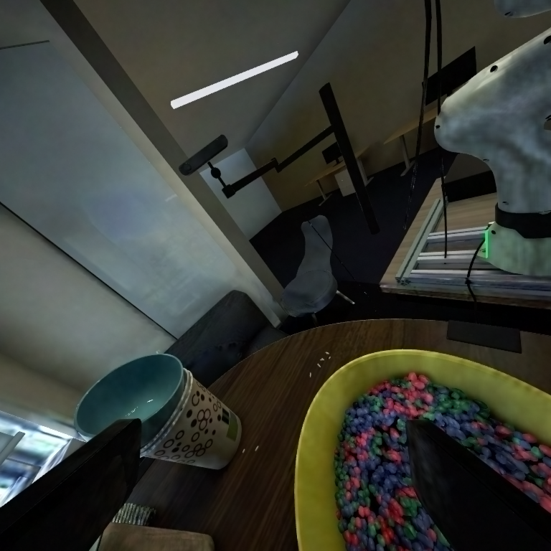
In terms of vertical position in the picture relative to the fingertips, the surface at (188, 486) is further down.
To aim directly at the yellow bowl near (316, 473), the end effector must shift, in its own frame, down.
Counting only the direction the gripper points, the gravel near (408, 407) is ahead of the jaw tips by 86 millimetres.
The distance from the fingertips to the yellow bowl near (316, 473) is 130 millimetres.
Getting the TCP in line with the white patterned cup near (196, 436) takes 88 millimetres left and 104 millimetres down.
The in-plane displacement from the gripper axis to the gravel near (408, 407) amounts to 113 millimetres right and 42 millimetres down.
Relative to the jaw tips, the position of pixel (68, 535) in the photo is lower.
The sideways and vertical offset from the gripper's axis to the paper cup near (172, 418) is 105 millimetres left and 73 millimetres down.
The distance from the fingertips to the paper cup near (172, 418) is 178 millimetres.
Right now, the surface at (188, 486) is 304 millimetres from the gripper tips.
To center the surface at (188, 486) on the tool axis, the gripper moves 116 millimetres left and 199 millimetres down.
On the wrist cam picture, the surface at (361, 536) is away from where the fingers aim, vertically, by 110 millimetres down.
